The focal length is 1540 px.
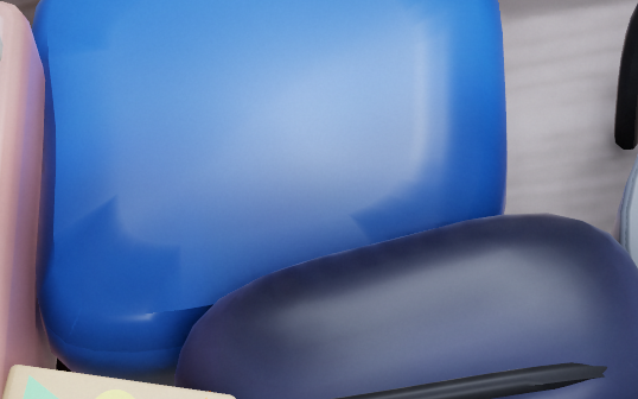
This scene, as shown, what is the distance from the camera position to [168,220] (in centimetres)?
39.8

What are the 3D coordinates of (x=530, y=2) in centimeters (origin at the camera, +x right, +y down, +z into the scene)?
(6.7, -6.3, 50.1)

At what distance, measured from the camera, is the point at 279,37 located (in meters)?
0.43

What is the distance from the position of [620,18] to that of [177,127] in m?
0.16

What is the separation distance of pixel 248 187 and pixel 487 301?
0.07 metres

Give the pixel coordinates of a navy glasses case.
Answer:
(497, 320)

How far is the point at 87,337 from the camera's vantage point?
39.1 cm

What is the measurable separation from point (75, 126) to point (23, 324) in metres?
0.06

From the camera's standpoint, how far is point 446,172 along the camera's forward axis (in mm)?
405

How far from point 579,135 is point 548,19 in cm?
4.4

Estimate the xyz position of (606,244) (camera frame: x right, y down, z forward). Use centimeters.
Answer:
(7.0, 1.1, 38.3)

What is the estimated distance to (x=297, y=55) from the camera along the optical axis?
0.42 m

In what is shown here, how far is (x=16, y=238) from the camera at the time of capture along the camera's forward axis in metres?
0.38

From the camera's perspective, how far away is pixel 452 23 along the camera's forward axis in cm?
42.9

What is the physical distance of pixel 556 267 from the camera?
37.3cm
